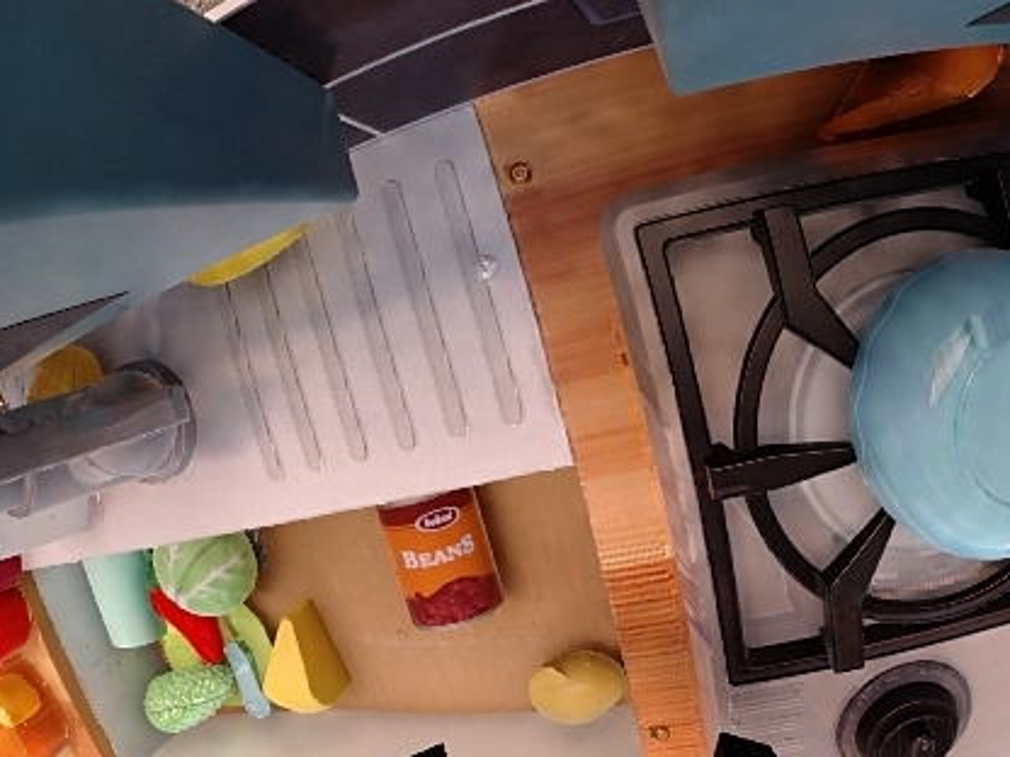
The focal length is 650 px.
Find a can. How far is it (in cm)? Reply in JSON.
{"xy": [428, 551], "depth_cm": 26.5}
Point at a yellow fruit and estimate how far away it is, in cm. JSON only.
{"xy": [581, 682], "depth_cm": 27.1}
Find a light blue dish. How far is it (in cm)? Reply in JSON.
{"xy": [962, 367], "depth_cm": 10.6}
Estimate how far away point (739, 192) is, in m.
0.151
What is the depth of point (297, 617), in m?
0.335
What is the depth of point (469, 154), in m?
0.180
